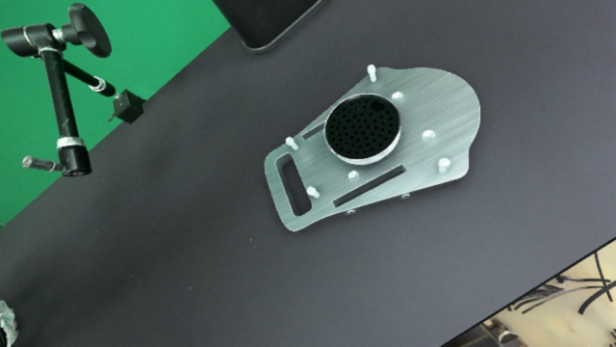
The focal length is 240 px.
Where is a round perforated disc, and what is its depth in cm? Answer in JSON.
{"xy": [364, 99], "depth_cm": 29.7}
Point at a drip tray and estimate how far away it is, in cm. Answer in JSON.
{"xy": [391, 147], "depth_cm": 26.5}
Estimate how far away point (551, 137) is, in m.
0.259
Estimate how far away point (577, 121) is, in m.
0.255
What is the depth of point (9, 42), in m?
0.345
